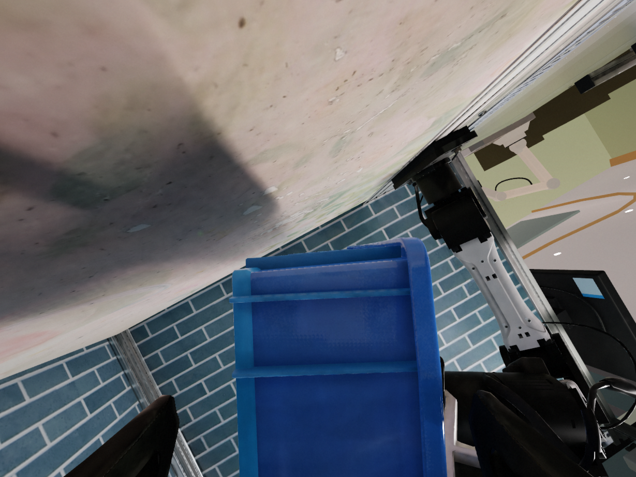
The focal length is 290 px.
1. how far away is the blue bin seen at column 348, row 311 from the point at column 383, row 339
Between the point at column 383, row 339 and the blue bin seen at column 348, row 311, the distance is 1.4 cm.
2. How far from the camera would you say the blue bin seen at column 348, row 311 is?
Looking through the camera, the blue bin seen at column 348, row 311 is about 8.9 cm away.
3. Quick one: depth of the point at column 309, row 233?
By my estimate, the point at column 309, row 233 is 79.7 cm from the camera.
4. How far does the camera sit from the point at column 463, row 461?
From where the picture was taken, the point at column 463, row 461 is about 14.8 cm away.
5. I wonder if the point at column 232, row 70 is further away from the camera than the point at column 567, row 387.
no
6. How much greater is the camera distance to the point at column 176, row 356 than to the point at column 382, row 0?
How much farther the point at column 176, row 356 is than the point at column 382, row 0 from the camera: 65.4 cm.
